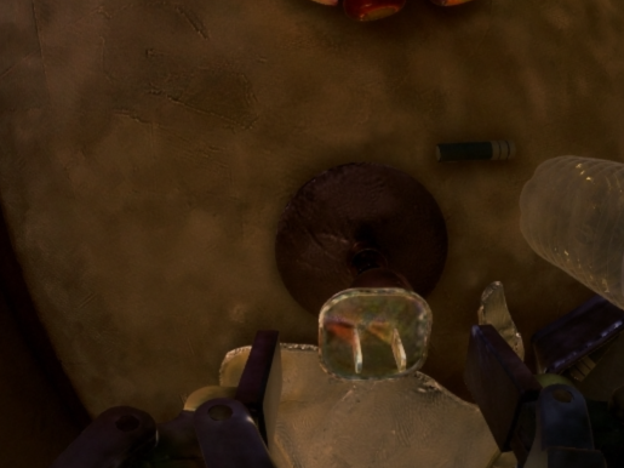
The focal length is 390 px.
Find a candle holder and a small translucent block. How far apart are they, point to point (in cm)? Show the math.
Candle holder: at (402, 241), depth ≈ 19.3 cm
Small translucent block: at (371, 335), depth ≈ 12.0 cm
Difference in the image plane ≈ 3.6 cm
Depth difference = 19.3 − 12.0 = 7.3 cm
Distance = √(difference in the image plane² + depth difference²) = √(3.6² + 7.3²) = 8.1 cm
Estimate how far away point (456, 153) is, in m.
0.19
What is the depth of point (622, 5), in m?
0.17
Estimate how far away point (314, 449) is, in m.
0.20
